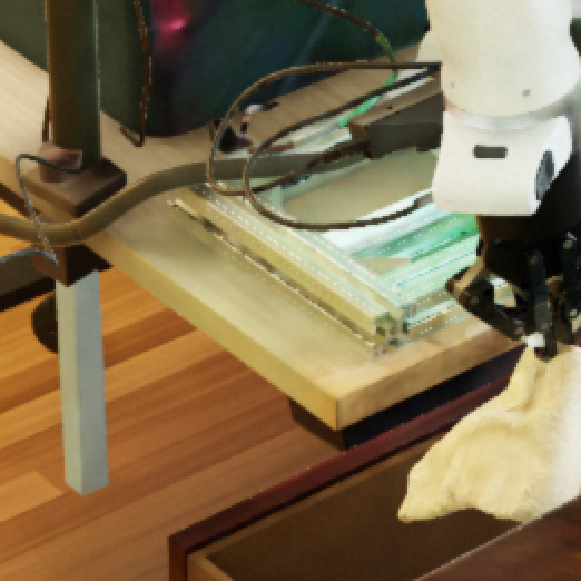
**Question:** farther from camera: the spot at x=130, y=377 than the white cloth at x=537, y=466?
**Answer:** yes

**Question:** How much farther off is the spot at x=92, y=41 than the spot at x=506, y=18, in m?
**Answer:** Roughly 0.47 m.

**Question:** Is it the case that the spot at x=47, y=510 lies farther from the camera than the spot at x=156, y=52?
**Answer:** yes

